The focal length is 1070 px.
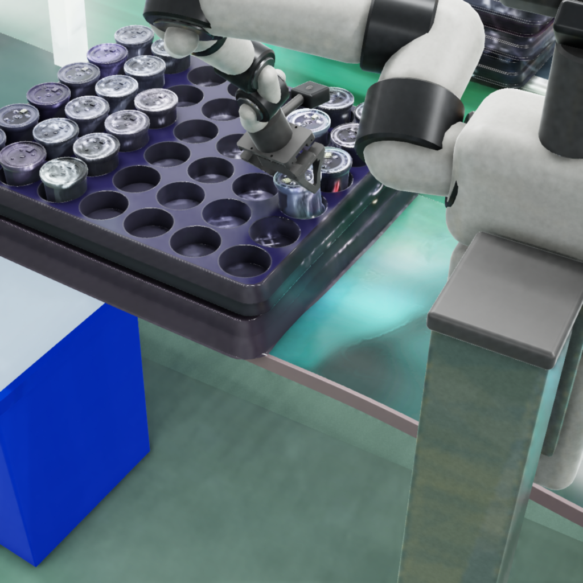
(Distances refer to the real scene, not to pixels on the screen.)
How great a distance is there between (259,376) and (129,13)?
2.863 feet

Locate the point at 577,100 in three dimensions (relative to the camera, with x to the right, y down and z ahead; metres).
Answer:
(0.235, -0.157, 0.876)

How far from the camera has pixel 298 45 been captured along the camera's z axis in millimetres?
1051

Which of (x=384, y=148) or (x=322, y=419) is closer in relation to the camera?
(x=384, y=148)

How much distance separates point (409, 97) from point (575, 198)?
0.583ft

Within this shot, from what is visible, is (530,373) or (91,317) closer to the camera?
(530,373)

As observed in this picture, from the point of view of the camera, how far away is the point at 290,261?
1.52 meters

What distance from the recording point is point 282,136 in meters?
1.49

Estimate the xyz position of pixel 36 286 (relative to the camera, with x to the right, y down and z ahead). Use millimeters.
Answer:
(-486, -9, 2039)

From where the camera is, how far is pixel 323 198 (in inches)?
63.94

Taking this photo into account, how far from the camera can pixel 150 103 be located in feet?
5.77

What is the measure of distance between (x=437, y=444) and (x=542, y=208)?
0.23 m

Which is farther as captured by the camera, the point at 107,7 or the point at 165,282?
the point at 107,7

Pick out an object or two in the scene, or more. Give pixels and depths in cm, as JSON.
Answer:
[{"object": "short cylinder", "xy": [158, 106], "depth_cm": 175.1}]

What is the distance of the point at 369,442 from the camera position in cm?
237.3

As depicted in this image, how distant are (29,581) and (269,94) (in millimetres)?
1197

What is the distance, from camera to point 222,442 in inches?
93.28

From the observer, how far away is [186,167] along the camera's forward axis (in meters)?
1.68
